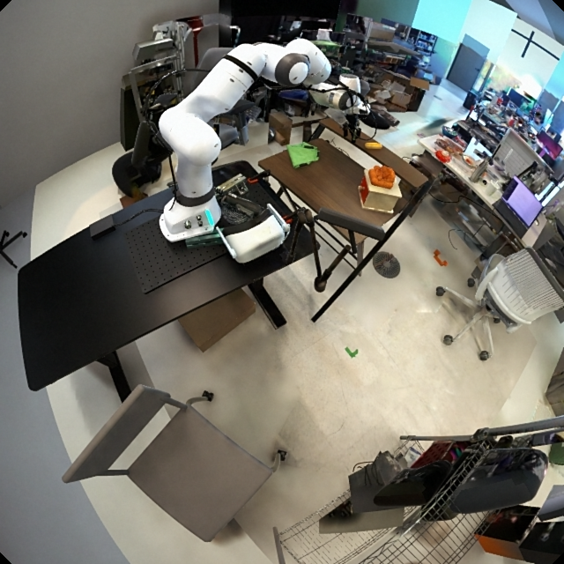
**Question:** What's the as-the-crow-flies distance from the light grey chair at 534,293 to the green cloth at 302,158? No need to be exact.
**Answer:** 57 inches

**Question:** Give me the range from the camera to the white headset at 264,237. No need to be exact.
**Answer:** 31 inches

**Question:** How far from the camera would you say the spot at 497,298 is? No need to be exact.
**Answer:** 47 inches

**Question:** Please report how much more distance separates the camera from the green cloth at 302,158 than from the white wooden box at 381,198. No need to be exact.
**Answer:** 7 inches

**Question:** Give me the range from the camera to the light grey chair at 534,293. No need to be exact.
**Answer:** 39 inches

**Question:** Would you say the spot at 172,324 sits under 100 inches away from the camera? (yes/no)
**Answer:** yes

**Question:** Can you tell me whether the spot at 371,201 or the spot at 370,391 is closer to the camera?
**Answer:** the spot at 371,201

